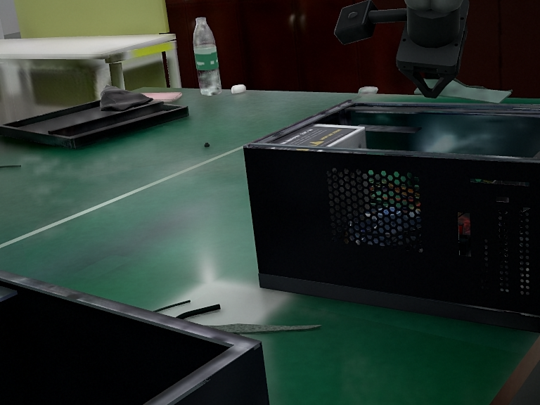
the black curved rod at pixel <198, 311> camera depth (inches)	37
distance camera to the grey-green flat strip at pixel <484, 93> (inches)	38
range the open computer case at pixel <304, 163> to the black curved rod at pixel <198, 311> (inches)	8
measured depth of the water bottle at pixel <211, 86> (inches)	89
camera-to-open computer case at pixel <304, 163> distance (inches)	36
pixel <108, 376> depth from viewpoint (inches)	24
